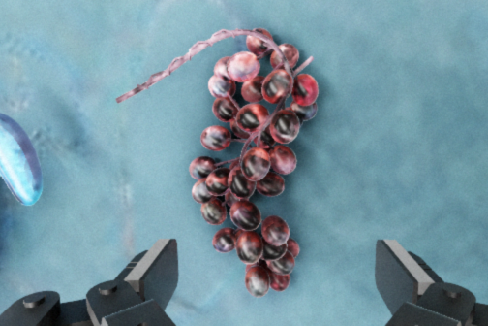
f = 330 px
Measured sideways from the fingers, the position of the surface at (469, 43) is 118 mm to the right.
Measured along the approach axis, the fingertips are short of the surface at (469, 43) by 73 mm.
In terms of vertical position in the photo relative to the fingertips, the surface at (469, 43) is further up.
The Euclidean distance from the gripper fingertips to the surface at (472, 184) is 148 mm.
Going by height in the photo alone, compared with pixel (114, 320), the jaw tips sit higher.
